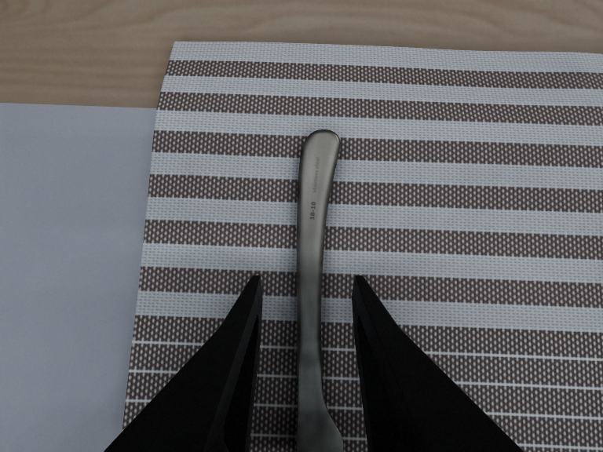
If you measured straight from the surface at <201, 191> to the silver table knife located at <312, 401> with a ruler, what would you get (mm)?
110 mm

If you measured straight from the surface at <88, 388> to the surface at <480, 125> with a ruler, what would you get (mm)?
228 mm

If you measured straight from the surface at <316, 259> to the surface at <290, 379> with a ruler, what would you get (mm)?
56 mm

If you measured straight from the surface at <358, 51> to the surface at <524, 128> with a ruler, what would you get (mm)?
95 mm

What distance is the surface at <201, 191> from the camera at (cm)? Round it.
17 cm

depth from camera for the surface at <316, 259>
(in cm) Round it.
16 cm

